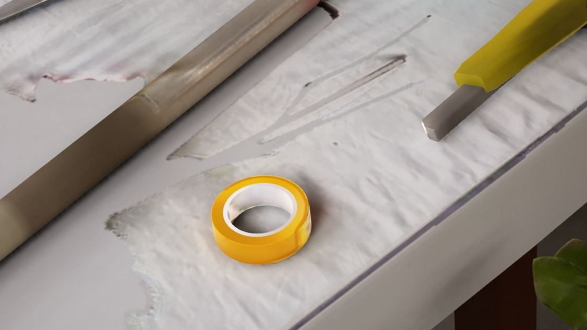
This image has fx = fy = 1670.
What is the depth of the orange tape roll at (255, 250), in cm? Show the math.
Physical size ≈ 4.7 cm
Edge pixels: (213, 226), (310, 212)
Apparent size = √((310 − 213)² + (226 − 212)²) = 98 px
Distance = focal length × physical size ÷ apparent size = 1670 × 4.7 ÷ 98 = 80.1 cm
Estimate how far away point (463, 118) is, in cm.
85.3
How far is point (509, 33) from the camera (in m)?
0.882
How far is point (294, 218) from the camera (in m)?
0.800
